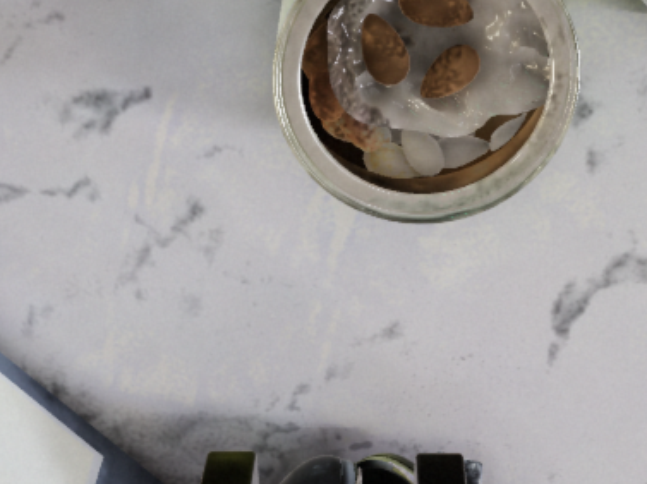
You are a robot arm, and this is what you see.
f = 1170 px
So how far away from us is the nut tin at x=316, y=50 in this picture? Use a full sentence. The distance from the camera to the nut tin at x=316, y=50 is 34.4cm.
Length of the straight line joining the nut tin at x=316, y=50 and the surface at x=436, y=266? Use a full sentence. The segment joining the nut tin at x=316, y=50 and the surface at x=436, y=266 has a length of 11.0cm.
Checking: how far is the surface at x=539, y=196 from my camera right now? Use a full sentence. As far as I can tell, the surface at x=539, y=196 is 40.9cm from the camera.
What depth would a depth sensor at the camera report for the almond at x=428, y=2? Use a full sentence. Seen from the camera, the almond at x=428, y=2 lies at a depth of 33.2cm.
how far away is the surface at x=457, y=103 from the almond at x=428, y=2
Use a full sentence. Between the almond at x=428, y=2 and the surface at x=457, y=103, the distance is 3.4cm.
Please report the distance between the lens and the surface at x=436, y=266. Use a full sentence. From the lens, the surface at x=436, y=266 is about 42.1cm away.
i need the depth for the surface at x=471, y=289
Use a full sentence. The camera is separated from the surface at x=471, y=289 by 42.4cm.
Distance from the surface at x=404, y=412 to the surface at x=539, y=196? Use a full sentence. Between the surface at x=539, y=196 and the surface at x=404, y=412, the distance is 10.1cm.
